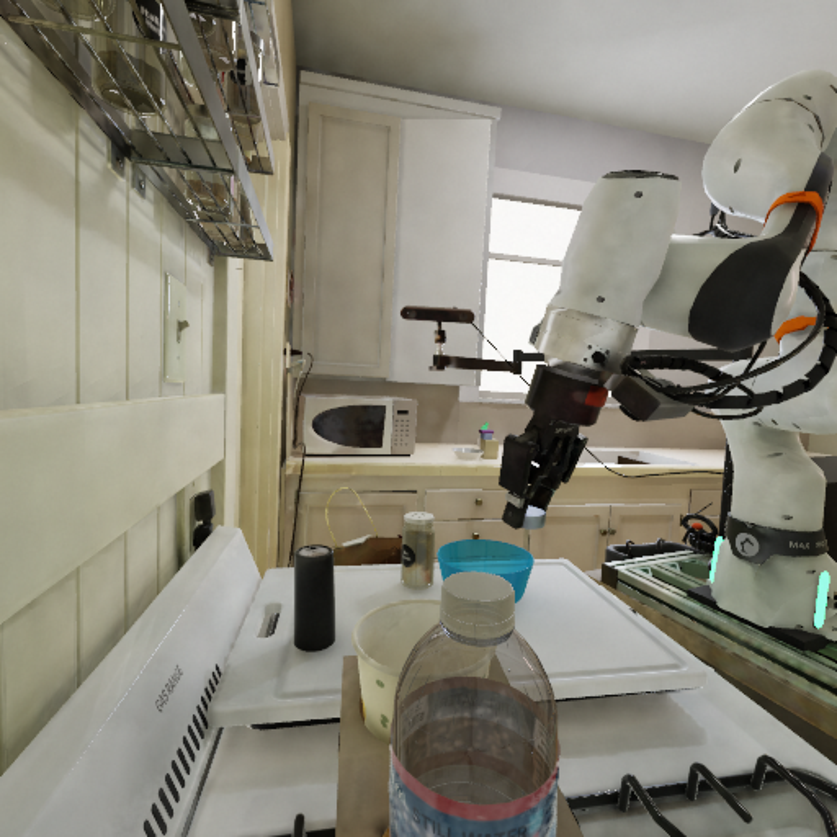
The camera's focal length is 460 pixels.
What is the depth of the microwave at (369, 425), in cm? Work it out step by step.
Actual size ≈ 49.8 cm
Edge pixels: (297, 425), (414, 425)
Size in pixels = 414 - 297 = 117 px
Distance from the camera = focal length * actual size / size in pixels = 460 * 49.8 / 117 = 195.8 cm
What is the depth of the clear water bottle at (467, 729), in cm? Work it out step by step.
Actual size ≈ 6.0 cm
Edge pixels: (390, 729), (557, 729)
Size in pixels = 557 - 390 = 167 px
Distance from the camera = focal length * actual size / size in pixels = 460 * 6.0 / 167 = 16.5 cm
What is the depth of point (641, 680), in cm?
41.9
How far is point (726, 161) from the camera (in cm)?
53.0
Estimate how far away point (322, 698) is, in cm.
38.1
